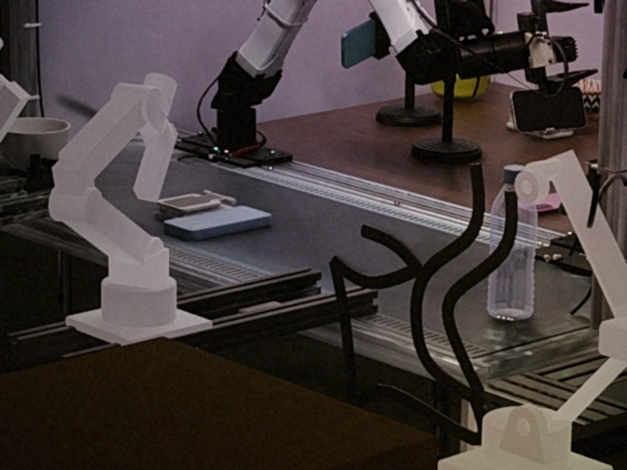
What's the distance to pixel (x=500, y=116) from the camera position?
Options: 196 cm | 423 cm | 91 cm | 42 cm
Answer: 423 cm
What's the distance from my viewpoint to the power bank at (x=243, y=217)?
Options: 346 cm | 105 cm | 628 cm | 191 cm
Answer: 346 cm
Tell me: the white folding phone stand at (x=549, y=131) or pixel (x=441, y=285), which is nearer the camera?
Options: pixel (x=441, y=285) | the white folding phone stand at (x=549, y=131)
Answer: pixel (x=441, y=285)
